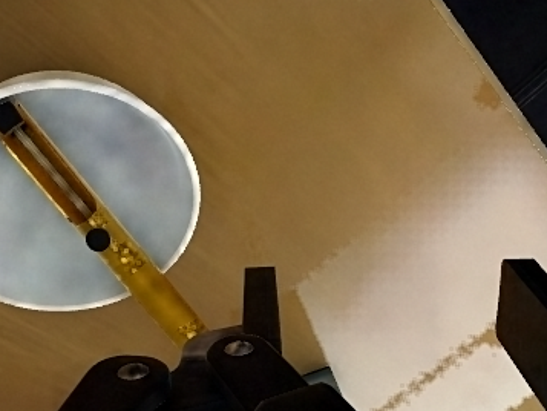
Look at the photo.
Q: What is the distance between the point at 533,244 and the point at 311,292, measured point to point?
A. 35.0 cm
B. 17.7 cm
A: B
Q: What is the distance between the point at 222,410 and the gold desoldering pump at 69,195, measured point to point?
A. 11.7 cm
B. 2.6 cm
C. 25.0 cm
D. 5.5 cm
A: C
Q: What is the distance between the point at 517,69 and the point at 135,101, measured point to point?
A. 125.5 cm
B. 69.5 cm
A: A
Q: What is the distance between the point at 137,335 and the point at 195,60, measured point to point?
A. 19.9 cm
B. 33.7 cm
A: A
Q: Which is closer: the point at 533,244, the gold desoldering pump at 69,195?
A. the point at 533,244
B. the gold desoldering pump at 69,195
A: B
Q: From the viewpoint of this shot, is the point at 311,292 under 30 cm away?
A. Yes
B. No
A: B
